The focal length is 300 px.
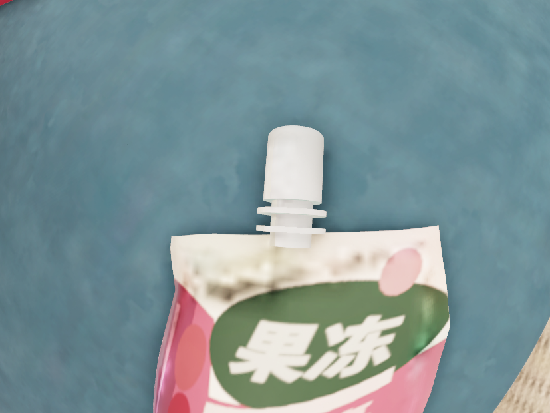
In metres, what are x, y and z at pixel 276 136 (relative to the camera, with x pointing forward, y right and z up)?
(0.083, 0.000, 0.020)

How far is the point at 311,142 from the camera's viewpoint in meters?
0.081

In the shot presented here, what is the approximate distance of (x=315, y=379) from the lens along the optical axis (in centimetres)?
7.0

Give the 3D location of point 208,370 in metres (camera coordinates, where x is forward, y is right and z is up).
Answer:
(0.074, -0.019, -0.045)

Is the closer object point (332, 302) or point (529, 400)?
point (332, 302)

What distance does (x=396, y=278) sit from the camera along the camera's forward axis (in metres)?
0.083

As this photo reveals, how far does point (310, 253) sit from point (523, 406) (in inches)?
11.31

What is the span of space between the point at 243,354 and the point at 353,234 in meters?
0.047

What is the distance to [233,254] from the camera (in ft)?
0.289

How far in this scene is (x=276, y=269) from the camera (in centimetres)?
8.4

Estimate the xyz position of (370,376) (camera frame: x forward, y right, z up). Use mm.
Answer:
(74, 25, -50)

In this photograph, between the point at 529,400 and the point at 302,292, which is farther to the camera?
the point at 529,400

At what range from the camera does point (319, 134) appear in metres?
0.083

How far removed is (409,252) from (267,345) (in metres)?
0.051

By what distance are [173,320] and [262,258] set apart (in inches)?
1.48

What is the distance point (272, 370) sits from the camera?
71 millimetres

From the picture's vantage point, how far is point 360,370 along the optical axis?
7.3cm

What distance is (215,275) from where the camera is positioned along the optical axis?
87mm

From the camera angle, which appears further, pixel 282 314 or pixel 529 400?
pixel 529 400

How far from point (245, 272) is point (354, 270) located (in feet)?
0.102
